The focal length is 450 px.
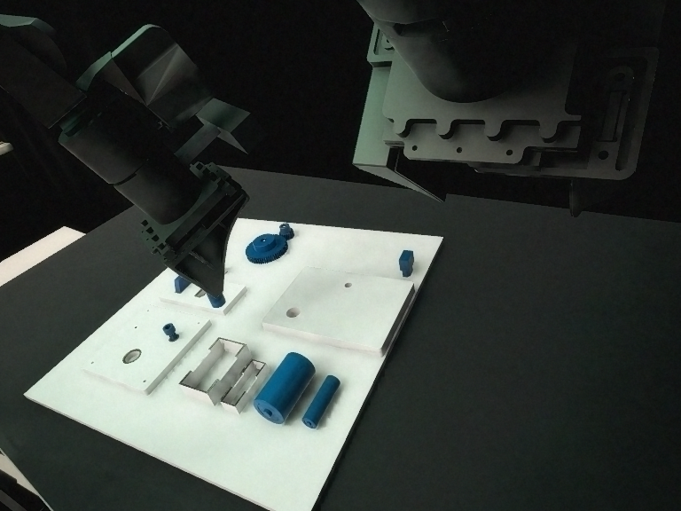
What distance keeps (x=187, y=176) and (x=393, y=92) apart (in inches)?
10.17

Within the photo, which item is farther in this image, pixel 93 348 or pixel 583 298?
pixel 93 348

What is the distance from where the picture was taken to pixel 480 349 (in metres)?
0.443

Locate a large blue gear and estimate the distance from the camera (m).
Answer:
(276, 244), 0.647 m

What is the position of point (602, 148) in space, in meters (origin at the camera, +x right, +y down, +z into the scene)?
(0.098, -0.040, 0.167)

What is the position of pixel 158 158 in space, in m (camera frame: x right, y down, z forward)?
(-0.153, -0.081, 0.374)

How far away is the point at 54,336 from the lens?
603 millimetres

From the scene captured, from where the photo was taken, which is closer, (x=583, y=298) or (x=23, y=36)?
(x=23, y=36)

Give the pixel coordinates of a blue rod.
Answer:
(317, 404)

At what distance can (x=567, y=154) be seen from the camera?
0.171m

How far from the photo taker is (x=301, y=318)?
50.4 centimetres

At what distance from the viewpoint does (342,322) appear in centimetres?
48.5

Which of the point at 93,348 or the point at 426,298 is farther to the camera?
the point at 93,348

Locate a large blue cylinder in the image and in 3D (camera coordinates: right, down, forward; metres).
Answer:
[279, 403], at (-0.054, 0.131, 0.397)

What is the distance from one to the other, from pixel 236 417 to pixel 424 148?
13.34 inches

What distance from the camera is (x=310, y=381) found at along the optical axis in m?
0.446

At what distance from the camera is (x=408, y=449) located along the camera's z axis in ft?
1.229

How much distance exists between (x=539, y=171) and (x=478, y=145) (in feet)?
0.087

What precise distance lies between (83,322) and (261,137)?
0.411 meters

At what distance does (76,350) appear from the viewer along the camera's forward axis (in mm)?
559
